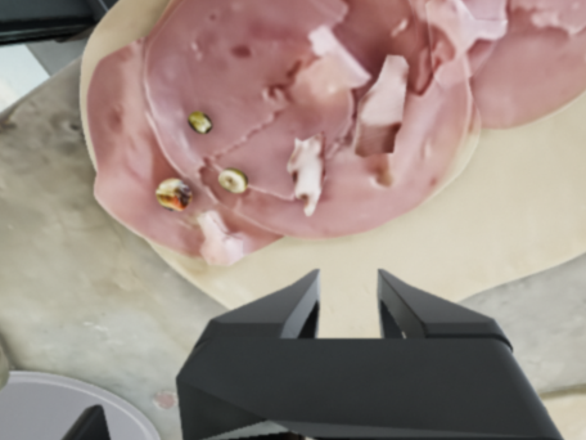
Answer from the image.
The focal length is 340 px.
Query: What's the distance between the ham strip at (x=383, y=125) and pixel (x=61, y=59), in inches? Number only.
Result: 42.2
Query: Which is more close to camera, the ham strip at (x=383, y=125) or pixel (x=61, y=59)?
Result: ham strip at (x=383, y=125)
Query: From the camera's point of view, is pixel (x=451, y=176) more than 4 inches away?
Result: yes
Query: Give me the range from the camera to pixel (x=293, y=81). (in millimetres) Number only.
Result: 152
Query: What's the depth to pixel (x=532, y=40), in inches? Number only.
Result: 5.1
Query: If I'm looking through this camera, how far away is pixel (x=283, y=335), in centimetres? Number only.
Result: 8.5
